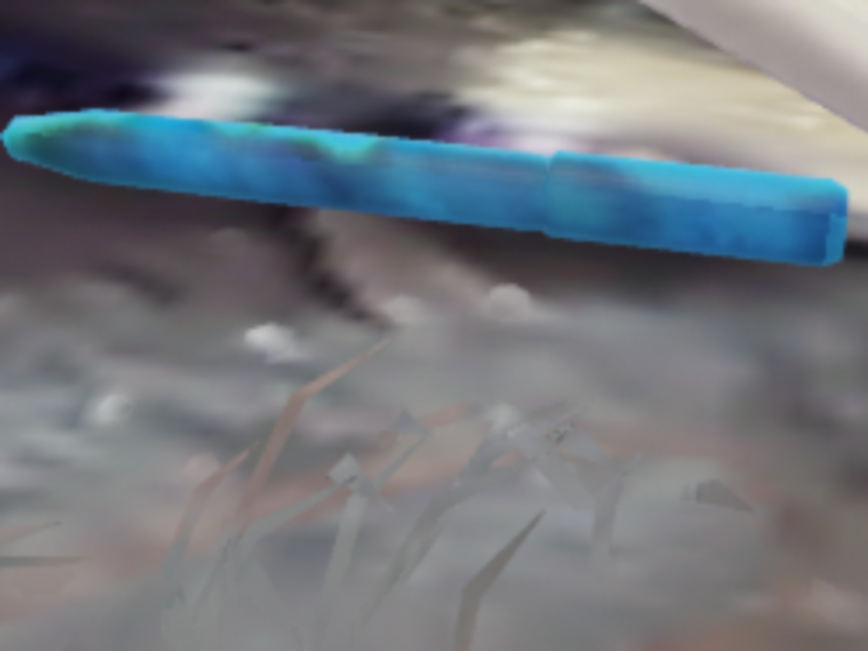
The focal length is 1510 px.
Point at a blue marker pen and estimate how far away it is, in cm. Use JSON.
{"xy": [782, 201], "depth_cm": 20.7}
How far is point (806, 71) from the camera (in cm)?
21.0
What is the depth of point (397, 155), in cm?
21.3
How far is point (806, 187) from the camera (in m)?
0.21
